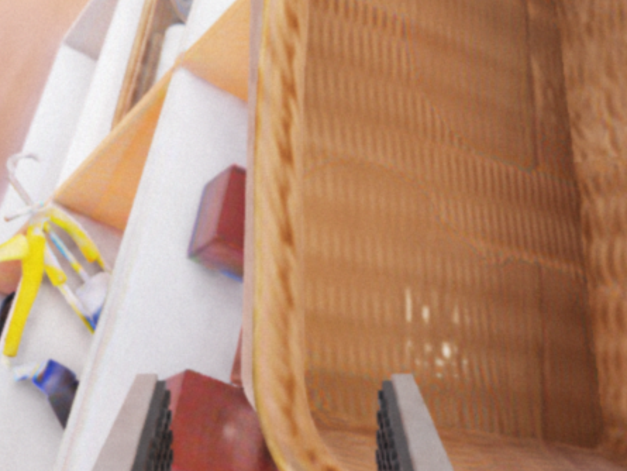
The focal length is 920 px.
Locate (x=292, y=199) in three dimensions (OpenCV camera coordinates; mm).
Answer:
(-6, -10, 254)

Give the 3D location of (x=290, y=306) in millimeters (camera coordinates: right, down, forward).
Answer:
(-6, 19, 243)

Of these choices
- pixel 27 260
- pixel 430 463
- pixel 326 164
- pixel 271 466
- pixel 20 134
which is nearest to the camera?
pixel 430 463

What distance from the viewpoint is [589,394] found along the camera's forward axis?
15.35 inches

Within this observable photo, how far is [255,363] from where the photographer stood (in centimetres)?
23.5

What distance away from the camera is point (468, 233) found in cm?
37.9

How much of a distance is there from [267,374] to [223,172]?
1.428 ft

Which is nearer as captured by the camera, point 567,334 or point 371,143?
point 371,143

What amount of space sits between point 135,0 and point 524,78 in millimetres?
743

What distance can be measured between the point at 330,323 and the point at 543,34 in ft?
0.686

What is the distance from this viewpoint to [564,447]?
36.9cm

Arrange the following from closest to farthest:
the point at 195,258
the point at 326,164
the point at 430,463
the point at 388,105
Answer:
the point at 430,463
the point at 326,164
the point at 388,105
the point at 195,258

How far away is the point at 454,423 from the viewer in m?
0.342

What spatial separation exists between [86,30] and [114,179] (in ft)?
1.704

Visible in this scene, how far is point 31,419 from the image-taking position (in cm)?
85.8

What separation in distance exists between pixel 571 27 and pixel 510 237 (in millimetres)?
131

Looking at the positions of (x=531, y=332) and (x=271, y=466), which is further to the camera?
(x=271, y=466)

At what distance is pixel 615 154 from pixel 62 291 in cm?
60.8

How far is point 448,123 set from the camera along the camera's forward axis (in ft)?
1.290

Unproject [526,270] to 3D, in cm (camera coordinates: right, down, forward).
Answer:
(9.0, 1.5, 39.2)

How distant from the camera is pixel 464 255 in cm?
37.3

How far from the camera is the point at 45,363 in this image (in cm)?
85.5

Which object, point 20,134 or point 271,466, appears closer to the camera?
point 271,466
